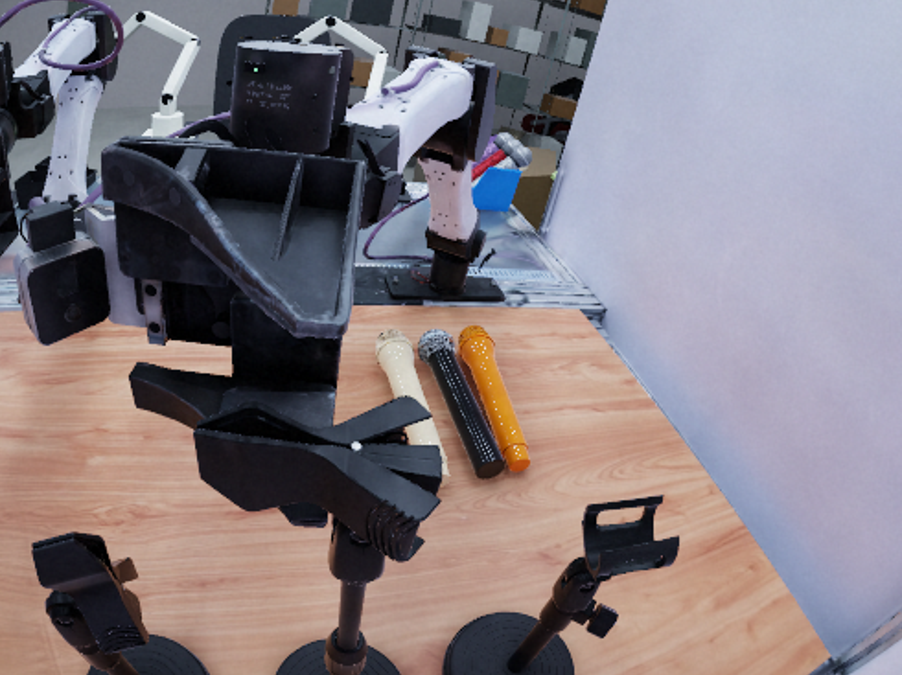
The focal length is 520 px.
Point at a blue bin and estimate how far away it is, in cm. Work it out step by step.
Location: (486, 195)
Opposite edges: (486, 209), (501, 167)
Span in the image = √((501 - 486)² + (209 - 167)²) = 45 px
True span ≈ 10.8 cm
Distance = focal length × true span / span in the image = 520 × 10.8 / 45 = 124.8 cm
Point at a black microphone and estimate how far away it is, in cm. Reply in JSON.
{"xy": [440, 348], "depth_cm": 67.8}
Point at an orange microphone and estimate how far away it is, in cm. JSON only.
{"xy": [475, 337], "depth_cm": 70.8}
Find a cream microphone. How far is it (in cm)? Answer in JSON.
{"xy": [404, 372], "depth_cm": 62.8}
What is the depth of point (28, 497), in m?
0.395
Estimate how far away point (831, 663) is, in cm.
43.8
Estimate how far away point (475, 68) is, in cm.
46.0
